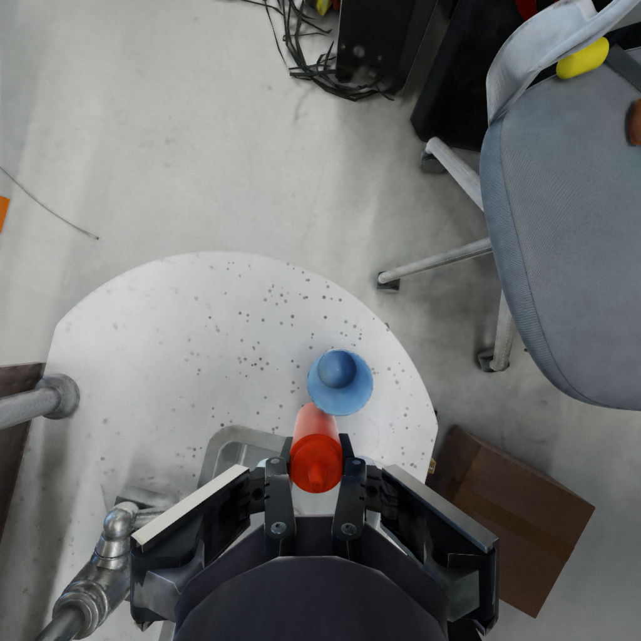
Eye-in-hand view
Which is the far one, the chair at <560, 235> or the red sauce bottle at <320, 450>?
The chair.
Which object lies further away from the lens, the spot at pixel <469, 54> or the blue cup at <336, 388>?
The spot at pixel <469, 54>.
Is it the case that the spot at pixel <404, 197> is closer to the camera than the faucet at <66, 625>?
No.
